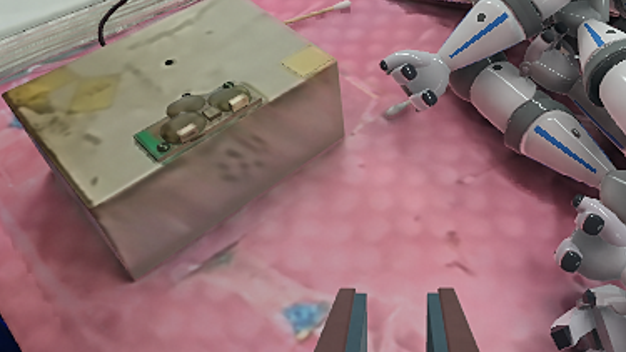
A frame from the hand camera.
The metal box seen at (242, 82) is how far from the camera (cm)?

27.1 cm

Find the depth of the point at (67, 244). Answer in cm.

29.2 cm

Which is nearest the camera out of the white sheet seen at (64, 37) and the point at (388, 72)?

the point at (388, 72)

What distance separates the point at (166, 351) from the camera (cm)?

25.2 cm

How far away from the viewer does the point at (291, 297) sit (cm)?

25.9 cm

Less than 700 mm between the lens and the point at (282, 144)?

yes

